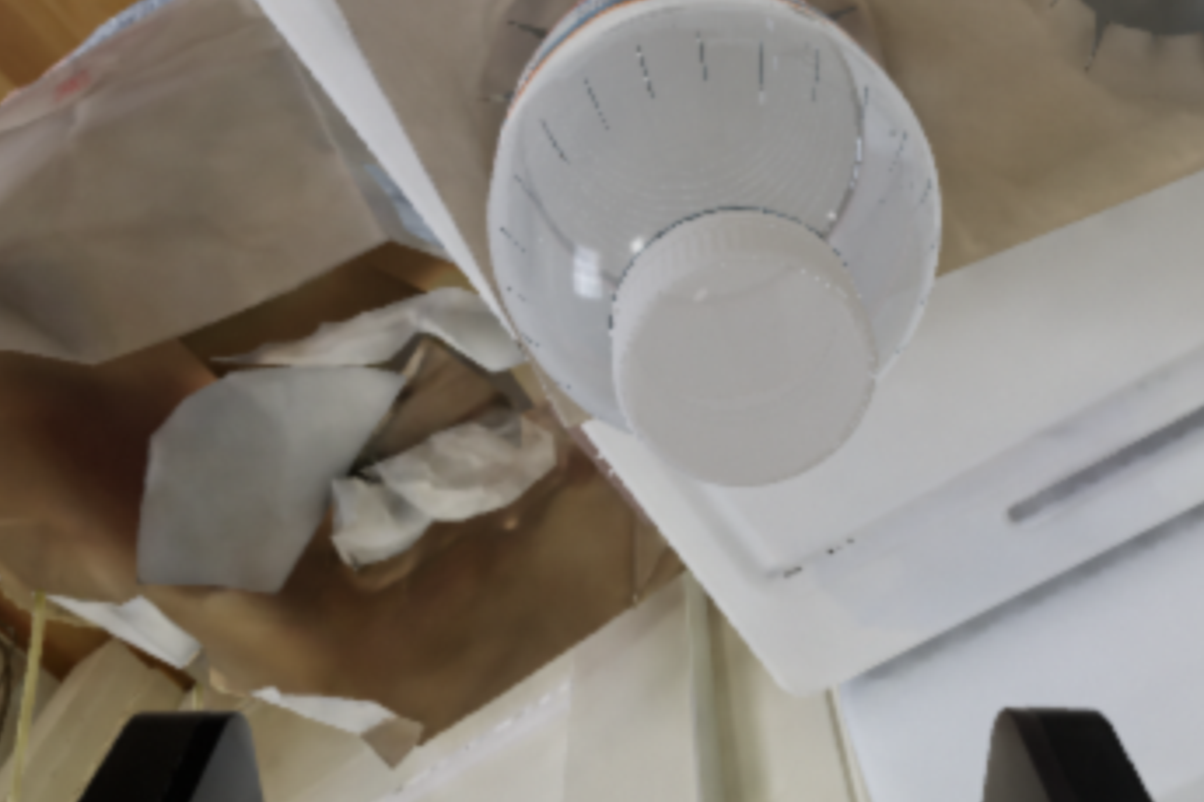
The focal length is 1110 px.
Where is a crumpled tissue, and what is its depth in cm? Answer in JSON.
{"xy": [481, 467], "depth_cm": 58.3}
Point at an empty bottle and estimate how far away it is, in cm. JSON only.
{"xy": [712, 68], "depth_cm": 13.2}
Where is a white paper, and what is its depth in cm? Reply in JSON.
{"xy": [250, 450], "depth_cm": 53.5}
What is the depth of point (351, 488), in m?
0.57
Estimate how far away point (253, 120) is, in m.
0.52
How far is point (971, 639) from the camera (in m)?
0.38
